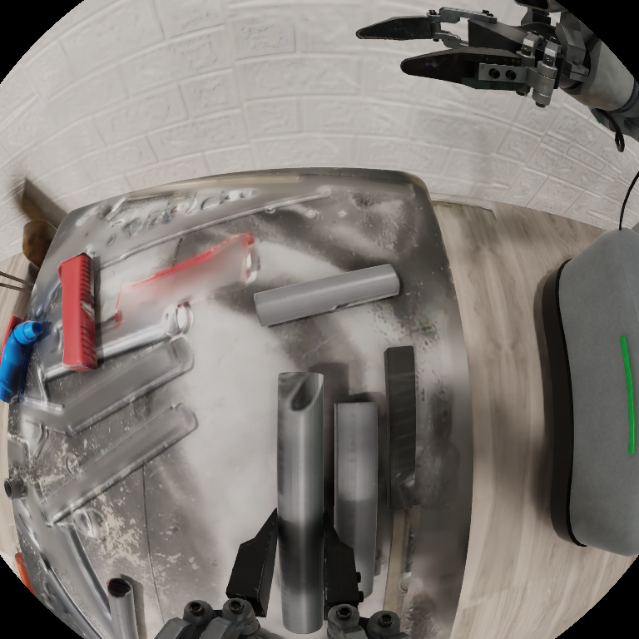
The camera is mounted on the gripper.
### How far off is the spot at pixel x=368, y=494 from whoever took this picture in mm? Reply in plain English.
It's 122 millimetres away.

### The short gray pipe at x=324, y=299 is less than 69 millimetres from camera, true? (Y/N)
N

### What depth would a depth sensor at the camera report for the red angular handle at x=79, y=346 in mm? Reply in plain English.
Estimated at 153 millimetres.

